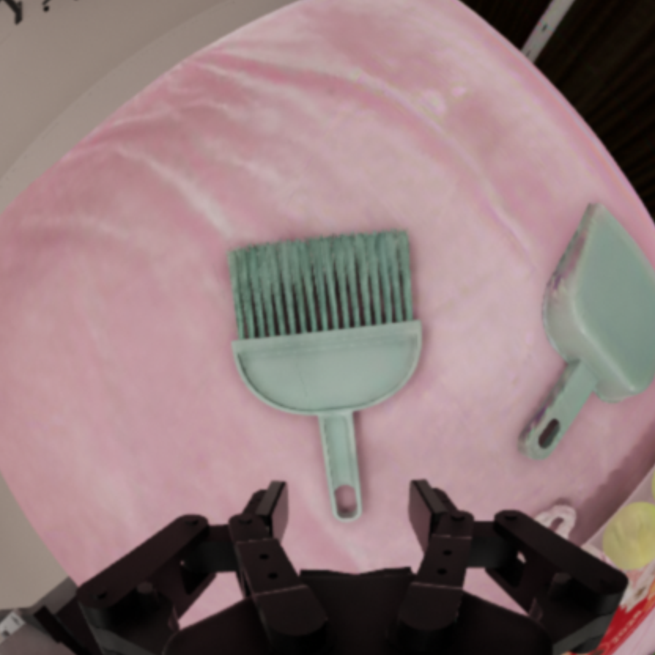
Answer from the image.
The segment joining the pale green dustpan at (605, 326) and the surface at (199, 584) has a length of 28.0 cm.
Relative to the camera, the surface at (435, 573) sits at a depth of 6.7 cm.
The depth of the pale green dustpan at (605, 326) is 19.3 cm.
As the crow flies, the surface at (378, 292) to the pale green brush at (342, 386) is 6.5 cm.
